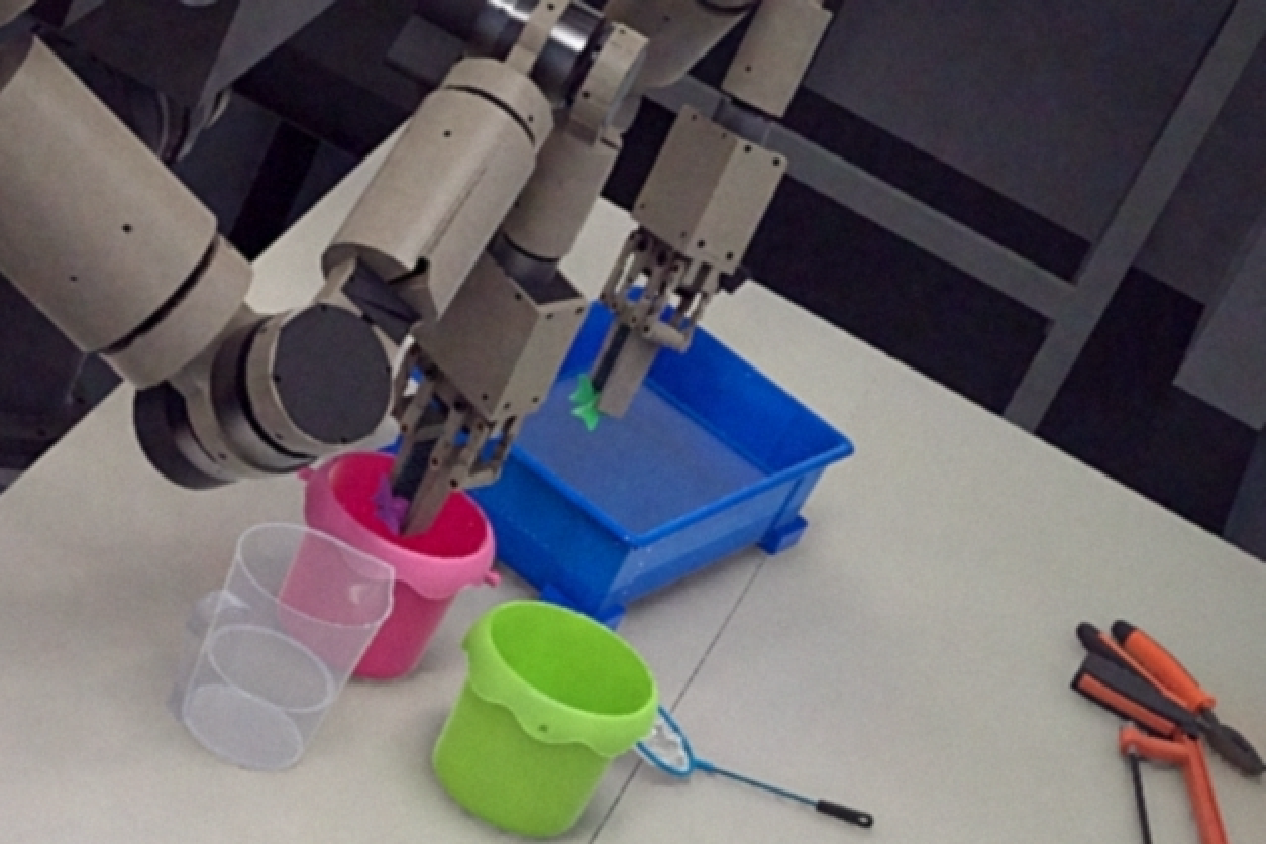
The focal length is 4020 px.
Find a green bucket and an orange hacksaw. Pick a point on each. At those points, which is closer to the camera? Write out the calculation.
Green bucket: pixel (528, 681), depth: about 235.5 cm
Orange hacksaw: pixel (1095, 675), depth: about 271.3 cm
Comparison: 235.5 < 271.3
Closer to the camera: green bucket
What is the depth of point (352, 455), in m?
2.377
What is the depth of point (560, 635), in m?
2.340
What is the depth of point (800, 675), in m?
2.589
